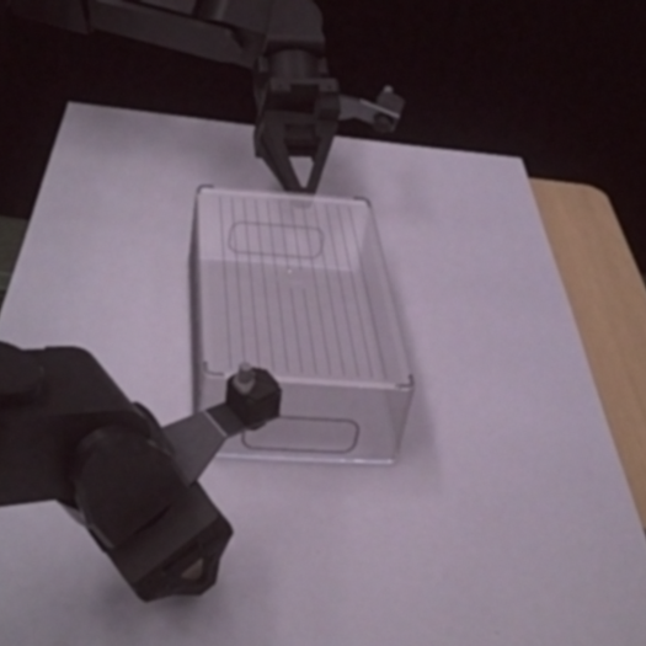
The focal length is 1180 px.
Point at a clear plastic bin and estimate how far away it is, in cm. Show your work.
Pixel: (292, 270)
Endpoints: (188, 320), (402, 328)
Span in the image = sqrt((402 - 188)^2 + (328 - 320)^2) = 214 px
Real span: about 16.7 cm
Depth = focal length * real span / span in the image = 1180 * 16.7 / 214 = 92.1 cm
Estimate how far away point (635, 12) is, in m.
2.096
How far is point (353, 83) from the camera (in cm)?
215.6
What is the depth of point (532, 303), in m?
1.081
